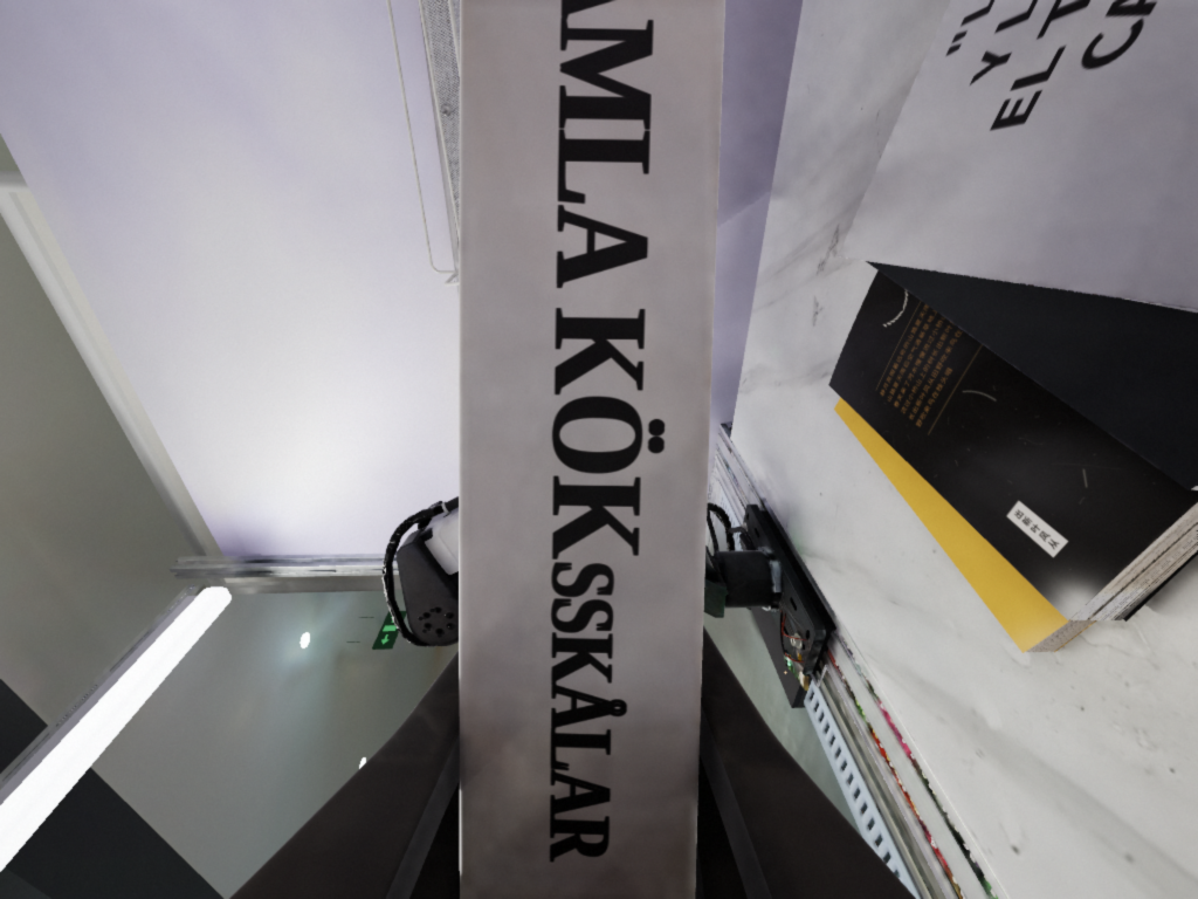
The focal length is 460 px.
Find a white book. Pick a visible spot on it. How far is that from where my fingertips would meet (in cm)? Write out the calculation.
Where the fingertips would meet: pixel (587, 641), depth ≈ 9.9 cm
White book: pixel (578, 686), depth ≈ 6.5 cm
Forward = object depth - fingertip depth = 6.5 - 9.9 = -3.4 cm
Right of the fingertips ≈ 0.0 cm
Down from the fingertips ≈ -0.8 cm
Distance = √(forward² + right² + down²) = √((-3.4)² + 0.0² + (-0.8)²) = 3.5 cm
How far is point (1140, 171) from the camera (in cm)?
13.1
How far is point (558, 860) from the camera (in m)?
0.067
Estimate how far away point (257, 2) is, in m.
0.490
